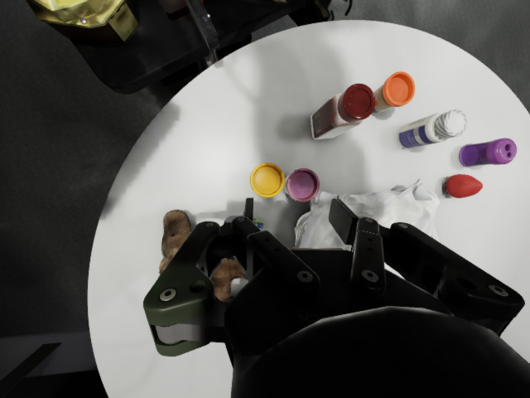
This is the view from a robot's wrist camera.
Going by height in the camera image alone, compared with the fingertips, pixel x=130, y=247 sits lower.
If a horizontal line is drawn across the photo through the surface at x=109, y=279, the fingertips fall above it.
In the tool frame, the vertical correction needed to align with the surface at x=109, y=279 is 0.168 m down.
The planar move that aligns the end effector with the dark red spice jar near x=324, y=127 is 0.072 m to the right and 0.057 m up.
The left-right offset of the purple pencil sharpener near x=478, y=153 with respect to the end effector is 0.379 m to the right.
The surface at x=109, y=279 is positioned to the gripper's left.
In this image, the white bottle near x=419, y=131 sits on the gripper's right.
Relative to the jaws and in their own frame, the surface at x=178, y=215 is 0.145 m to the left, 0.059 m down and 0.098 m forward.
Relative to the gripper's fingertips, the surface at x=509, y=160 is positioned 0.407 m to the right, 0.002 m up and 0.163 m forward.
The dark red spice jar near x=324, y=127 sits 0.293 m from the camera.
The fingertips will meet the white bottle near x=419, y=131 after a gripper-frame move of 0.239 m to the right, 0.049 m up and 0.173 m forward.
